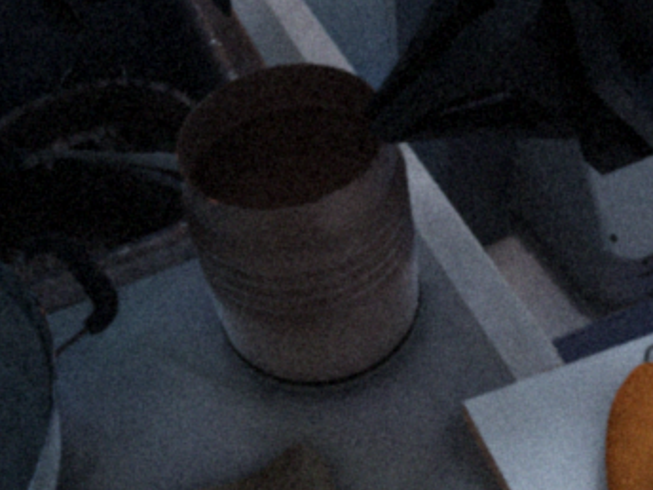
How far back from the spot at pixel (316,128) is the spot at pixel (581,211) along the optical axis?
approximately 599mm
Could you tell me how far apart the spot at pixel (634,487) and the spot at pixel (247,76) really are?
approximately 273mm
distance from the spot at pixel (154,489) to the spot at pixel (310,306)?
approximately 143mm
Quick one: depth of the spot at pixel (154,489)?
approximately 416mm
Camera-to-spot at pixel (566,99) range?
approximately 268mm
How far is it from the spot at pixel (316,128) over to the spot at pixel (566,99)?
approximately 194mm
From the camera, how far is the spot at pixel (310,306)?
approximately 377mm
